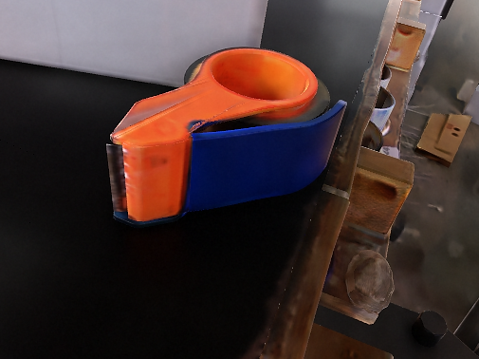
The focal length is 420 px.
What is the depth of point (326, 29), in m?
0.539
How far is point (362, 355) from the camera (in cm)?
32.4
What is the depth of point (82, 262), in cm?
22.5
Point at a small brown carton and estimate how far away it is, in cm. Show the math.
Pixel: (451, 133)
Opposite edges: (426, 126), (460, 142)
Span in the image = √((460 − 426)² + (142 − 126)²) = 38 px
True span ≈ 16.9 cm
Distance = focal length × true span / span in the image = 420 × 16.9 / 38 = 186.8 cm
